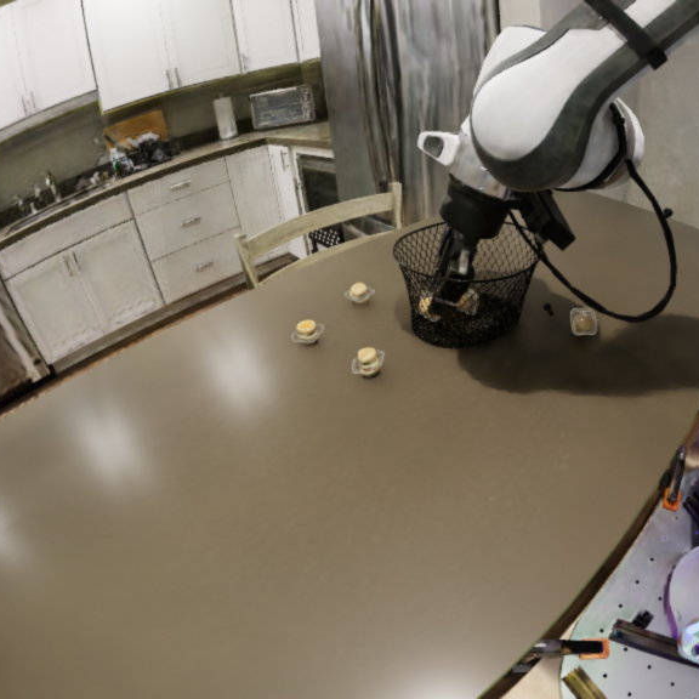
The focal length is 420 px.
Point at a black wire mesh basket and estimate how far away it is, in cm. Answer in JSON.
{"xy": [527, 282], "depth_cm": 47.9}
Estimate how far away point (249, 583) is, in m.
0.300
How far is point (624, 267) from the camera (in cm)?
65.2
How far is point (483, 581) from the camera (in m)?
0.286
